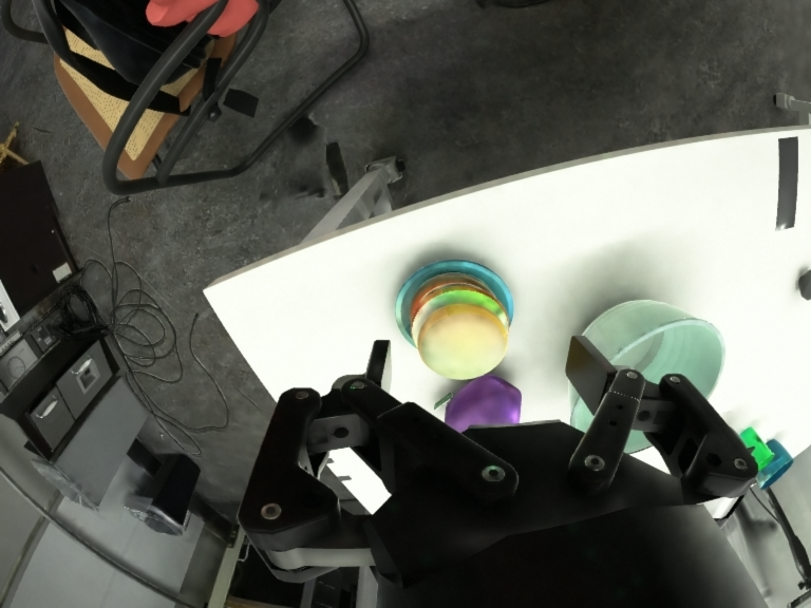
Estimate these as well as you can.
To grasp pixel (233, 303), the jaws have to slide left.
To grasp pixel (757, 303), the jaws have to slide right.
To grasp pixel (770, 293), the jaws have to slide right.
In this image, the depth of pixel (770, 293) is roughly eleven inches.
